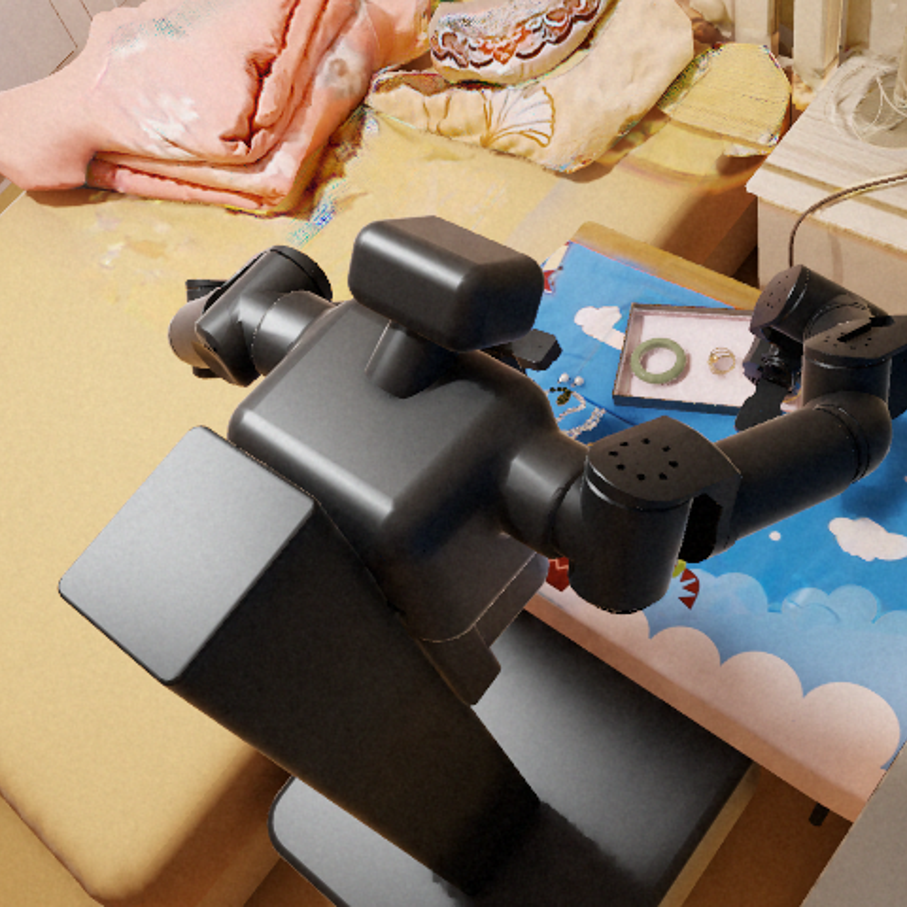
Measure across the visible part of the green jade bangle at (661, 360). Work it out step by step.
Real size ≈ 8.0 cm
Edges: (631, 360), (685, 360)
Size in the image = 685 − 631 = 54 px
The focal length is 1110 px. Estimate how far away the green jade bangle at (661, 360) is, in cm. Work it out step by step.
Depth = focal length × real size ÷ size in the image = 1110 × 8.0 ÷ 54 = 164.4 cm
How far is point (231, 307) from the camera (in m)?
1.126
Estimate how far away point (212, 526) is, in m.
0.863
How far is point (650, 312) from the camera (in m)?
1.758
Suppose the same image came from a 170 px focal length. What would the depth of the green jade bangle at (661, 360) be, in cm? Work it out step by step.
Depth = focal length × real size ÷ size in the image = 170 × 8.0 ÷ 54 = 25.2 cm
